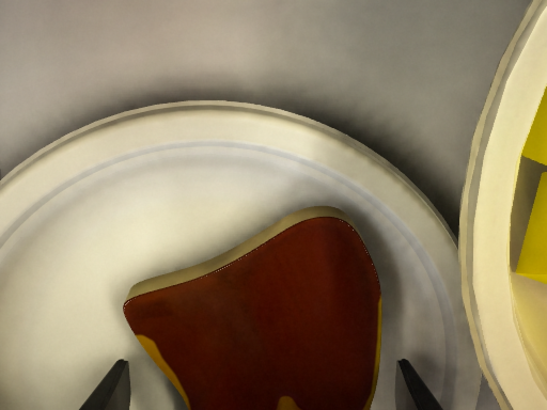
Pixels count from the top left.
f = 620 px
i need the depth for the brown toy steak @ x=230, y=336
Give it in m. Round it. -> 0.16m
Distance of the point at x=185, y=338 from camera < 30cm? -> Yes
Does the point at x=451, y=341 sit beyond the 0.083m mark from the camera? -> Yes
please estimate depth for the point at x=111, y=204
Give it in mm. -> 159mm
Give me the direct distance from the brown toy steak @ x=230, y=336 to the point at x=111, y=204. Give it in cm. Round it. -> 5cm
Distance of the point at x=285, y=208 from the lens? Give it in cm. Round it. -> 17cm
